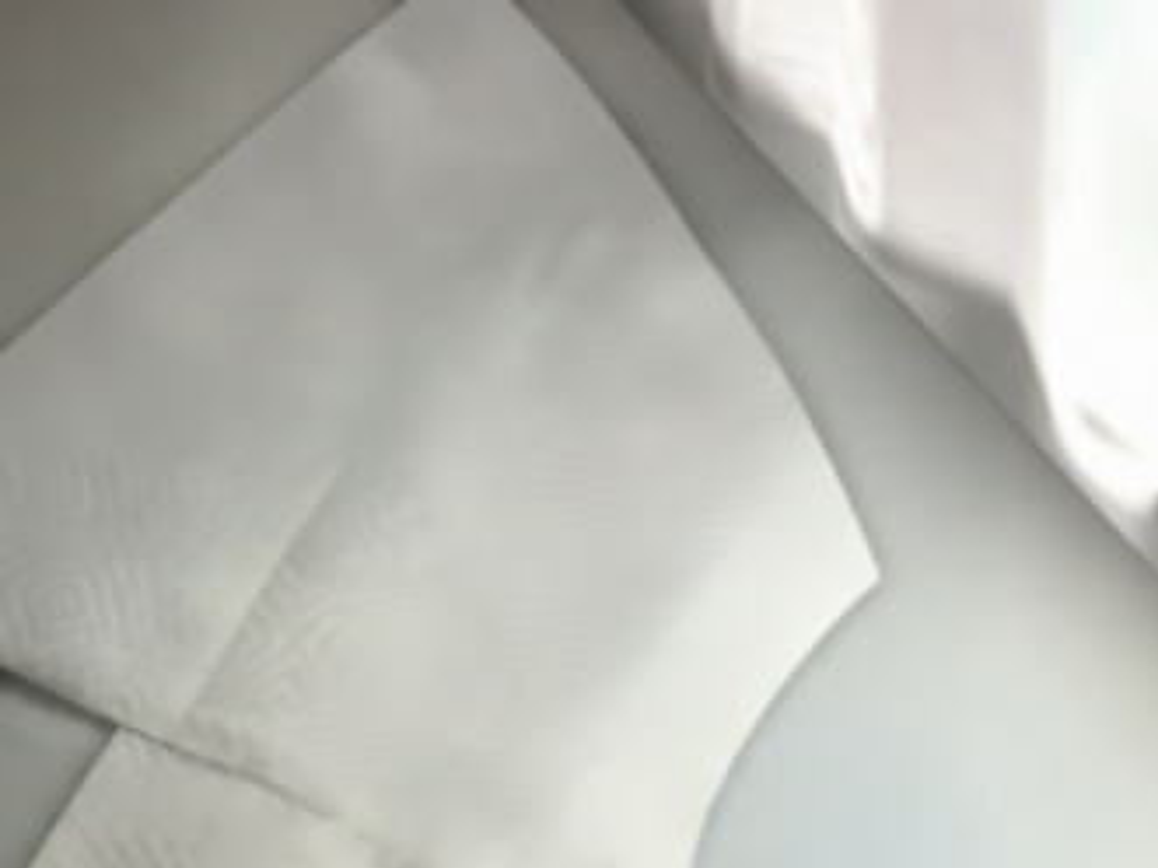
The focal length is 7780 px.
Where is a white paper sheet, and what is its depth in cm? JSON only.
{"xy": [344, 411], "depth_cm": 271.2}
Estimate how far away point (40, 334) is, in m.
2.731
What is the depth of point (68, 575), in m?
2.679
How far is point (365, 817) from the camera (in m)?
2.647
